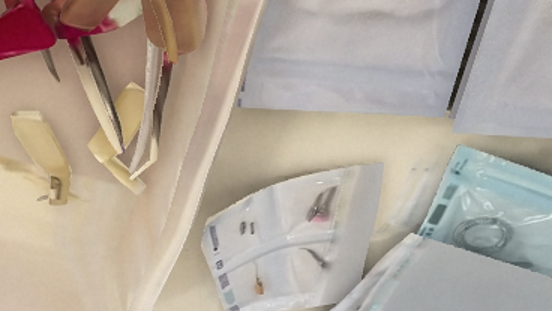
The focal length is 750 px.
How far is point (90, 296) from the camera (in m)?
0.430
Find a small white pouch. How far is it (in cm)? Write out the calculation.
Pixel: (323, 242)
Edge pixels: (207, 260), (373, 229)
Span in the image = √((373 − 207)² + (260 − 229)²) = 169 px
Real span ≈ 9.9 cm
Distance = focal length × real span / span in the image = 750 × 9.9 / 169 = 43.9 cm
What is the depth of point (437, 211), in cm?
42.0
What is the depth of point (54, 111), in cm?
37.6
